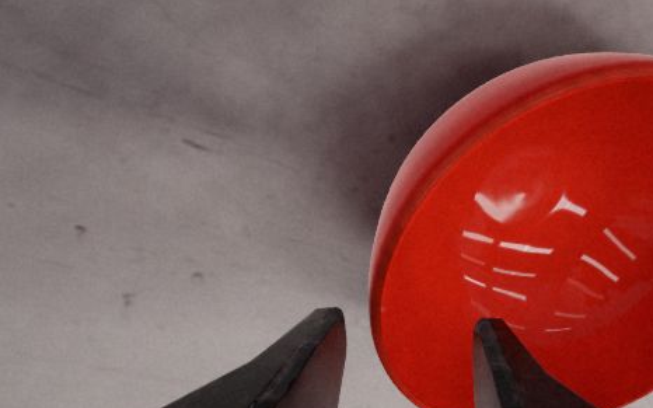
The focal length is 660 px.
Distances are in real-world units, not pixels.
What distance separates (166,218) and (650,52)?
151mm

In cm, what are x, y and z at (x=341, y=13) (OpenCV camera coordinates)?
(0.5, -4.8, 17.5)

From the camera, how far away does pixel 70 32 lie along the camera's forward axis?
0.561 feet

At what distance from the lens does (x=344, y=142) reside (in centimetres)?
19.4

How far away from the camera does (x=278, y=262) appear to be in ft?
0.697

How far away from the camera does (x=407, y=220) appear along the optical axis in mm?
140

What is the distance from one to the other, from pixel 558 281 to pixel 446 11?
9.3 cm

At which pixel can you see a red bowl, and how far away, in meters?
[613,184], 0.195 meters

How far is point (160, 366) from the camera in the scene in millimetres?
228

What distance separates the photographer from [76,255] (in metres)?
0.202

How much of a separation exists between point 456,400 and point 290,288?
0.218 feet

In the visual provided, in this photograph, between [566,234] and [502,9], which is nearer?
[502,9]

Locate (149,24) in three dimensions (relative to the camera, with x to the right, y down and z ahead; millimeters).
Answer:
(-40, -42, 172)

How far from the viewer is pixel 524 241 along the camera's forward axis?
0.206 m

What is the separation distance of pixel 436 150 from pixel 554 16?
7.1 centimetres

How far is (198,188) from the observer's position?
0.642 feet
